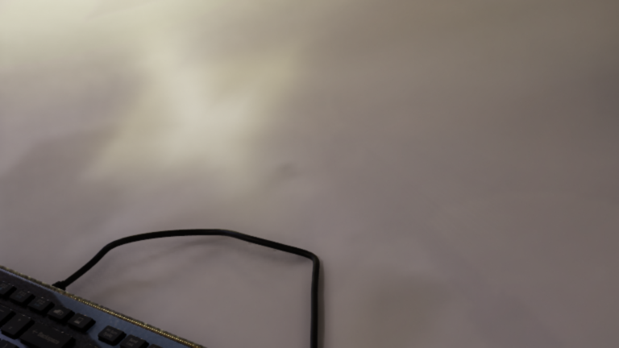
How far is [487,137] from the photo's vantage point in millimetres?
796

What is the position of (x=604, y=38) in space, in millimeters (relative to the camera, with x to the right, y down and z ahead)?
(208, -96, 873)

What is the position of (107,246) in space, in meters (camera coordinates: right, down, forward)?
(-0.123, 0.044, 0.756)

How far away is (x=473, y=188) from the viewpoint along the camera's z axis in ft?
2.46

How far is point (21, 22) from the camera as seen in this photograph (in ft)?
3.92

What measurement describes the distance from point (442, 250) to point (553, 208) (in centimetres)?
6.9

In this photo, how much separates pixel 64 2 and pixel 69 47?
122 mm

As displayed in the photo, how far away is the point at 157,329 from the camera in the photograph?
0.66 meters

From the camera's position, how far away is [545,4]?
944mm

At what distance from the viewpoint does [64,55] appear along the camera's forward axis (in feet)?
3.59

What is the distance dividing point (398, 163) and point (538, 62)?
14.4 cm

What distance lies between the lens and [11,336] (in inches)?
27.32

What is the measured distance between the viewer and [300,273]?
717mm

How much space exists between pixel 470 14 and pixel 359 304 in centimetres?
35.8

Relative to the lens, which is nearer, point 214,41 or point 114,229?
point 114,229

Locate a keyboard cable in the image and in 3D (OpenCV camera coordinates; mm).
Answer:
[284,246], at (-15, 43, 730)

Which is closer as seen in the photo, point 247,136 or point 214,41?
point 247,136
